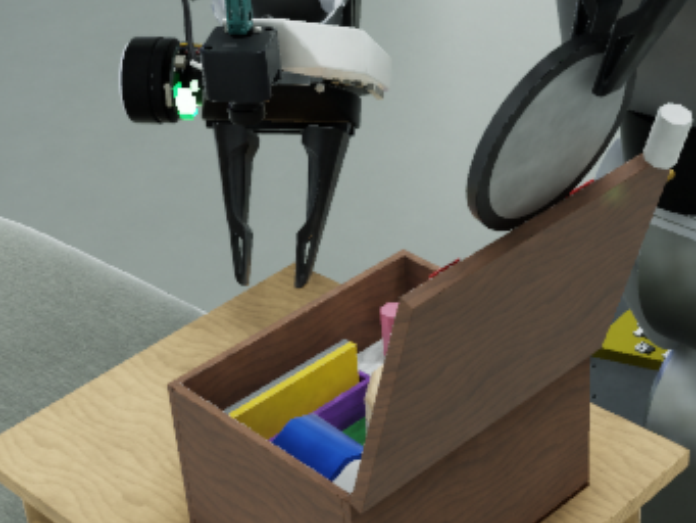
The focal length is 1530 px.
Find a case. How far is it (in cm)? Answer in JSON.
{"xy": [445, 417], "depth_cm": 53.3}
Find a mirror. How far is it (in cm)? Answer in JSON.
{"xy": [535, 141], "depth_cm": 47.1}
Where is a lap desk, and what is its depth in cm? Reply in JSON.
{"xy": [109, 436], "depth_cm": 70.4}
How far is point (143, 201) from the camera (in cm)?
182.5
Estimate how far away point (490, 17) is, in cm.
222.0
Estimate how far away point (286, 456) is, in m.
0.56
